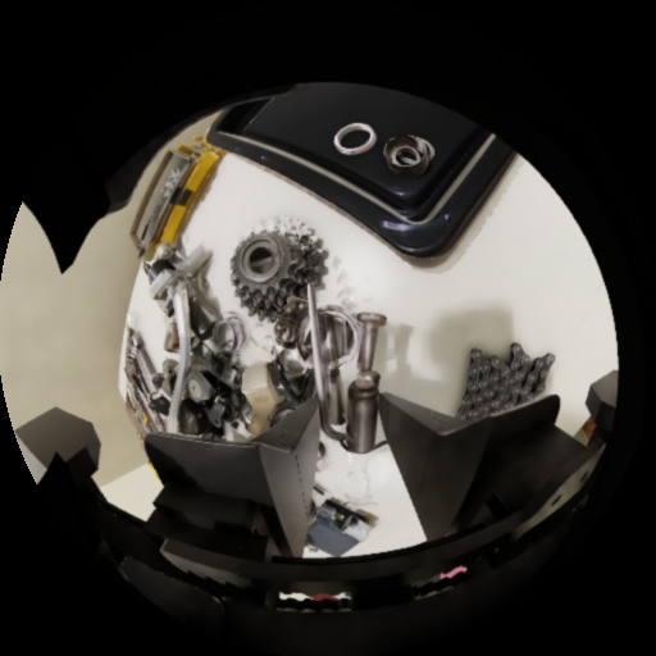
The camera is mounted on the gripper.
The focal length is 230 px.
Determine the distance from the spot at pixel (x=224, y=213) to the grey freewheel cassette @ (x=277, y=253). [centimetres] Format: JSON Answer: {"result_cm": 12.1}
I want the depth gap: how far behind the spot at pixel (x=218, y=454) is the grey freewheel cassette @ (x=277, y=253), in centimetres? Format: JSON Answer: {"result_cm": 12.7}
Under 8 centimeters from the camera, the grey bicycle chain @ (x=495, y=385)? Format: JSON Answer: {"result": false}
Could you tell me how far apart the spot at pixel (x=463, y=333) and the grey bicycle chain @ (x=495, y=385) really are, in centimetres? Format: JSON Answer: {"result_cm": 4.8}
